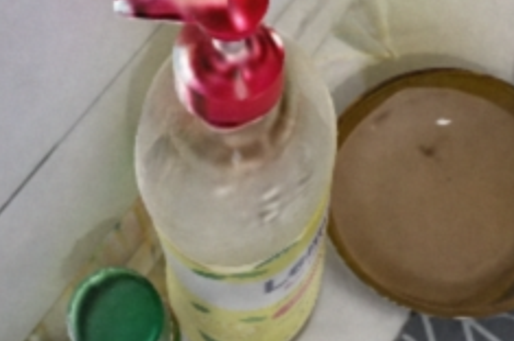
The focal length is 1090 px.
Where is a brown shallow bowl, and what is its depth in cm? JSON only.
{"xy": [510, 221], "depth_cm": 58.5}
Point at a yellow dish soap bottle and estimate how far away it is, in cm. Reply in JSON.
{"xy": [259, 276], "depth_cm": 42.1}
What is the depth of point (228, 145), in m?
0.379
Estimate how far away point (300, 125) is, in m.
0.395
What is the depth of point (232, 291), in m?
0.430
